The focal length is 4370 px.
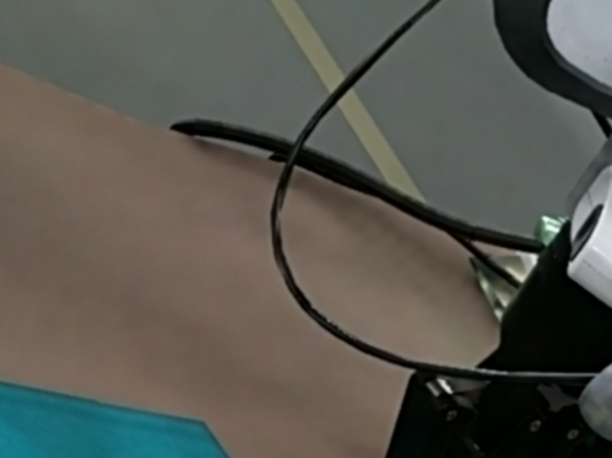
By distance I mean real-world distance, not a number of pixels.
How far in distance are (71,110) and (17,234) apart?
0.197 m

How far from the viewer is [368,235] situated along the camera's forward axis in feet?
8.601

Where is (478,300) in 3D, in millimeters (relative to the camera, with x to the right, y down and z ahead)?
(104, 43, 2633)

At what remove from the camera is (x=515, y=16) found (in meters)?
1.879

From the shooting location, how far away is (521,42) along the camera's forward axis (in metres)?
1.882

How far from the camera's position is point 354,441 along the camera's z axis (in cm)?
236.5

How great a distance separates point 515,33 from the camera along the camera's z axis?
1.883m

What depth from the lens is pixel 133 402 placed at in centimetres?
225.3

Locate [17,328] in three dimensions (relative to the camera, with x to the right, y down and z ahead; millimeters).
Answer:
(-148, 51, 2248)

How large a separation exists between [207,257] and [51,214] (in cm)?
11.2

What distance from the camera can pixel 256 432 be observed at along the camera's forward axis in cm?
230.6

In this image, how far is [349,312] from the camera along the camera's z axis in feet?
8.229

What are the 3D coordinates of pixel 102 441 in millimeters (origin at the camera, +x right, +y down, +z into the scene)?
(-102, 106, 2184)

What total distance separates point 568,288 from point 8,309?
1.372ft

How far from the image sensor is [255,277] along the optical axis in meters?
2.474
